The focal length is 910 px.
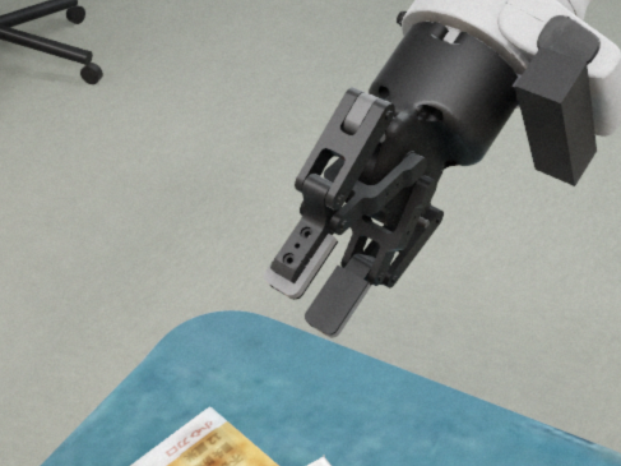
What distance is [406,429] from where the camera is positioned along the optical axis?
2.178ft

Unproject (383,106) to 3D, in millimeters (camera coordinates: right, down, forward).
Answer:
(35, -61, 443)

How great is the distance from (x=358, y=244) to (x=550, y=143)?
121 mm

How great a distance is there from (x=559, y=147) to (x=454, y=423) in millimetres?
261

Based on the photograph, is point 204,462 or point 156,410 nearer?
point 204,462

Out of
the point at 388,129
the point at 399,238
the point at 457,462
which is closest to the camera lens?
the point at 388,129

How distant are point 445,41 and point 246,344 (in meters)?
0.326

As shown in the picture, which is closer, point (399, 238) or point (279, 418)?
point (399, 238)

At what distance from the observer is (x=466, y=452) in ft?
2.131

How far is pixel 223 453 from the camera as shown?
1.731 feet

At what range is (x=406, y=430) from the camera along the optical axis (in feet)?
2.175

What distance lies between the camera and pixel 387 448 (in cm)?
65.1

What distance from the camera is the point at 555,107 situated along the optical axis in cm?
44.7

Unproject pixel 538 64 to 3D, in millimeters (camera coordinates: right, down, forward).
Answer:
(113, -83, 452)

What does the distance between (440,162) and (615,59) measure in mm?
112

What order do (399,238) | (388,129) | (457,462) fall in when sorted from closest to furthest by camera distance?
(388,129)
(399,238)
(457,462)

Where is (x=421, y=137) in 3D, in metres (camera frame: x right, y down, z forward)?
(0.060, -0.051, 0.490)

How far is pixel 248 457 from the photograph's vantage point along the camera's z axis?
0.525 meters

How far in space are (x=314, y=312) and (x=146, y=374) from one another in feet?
0.760

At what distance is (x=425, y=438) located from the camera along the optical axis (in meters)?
0.658

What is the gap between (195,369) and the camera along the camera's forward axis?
0.705 meters

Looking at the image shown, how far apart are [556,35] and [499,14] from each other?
0.031 m

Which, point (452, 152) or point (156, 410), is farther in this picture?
point (156, 410)
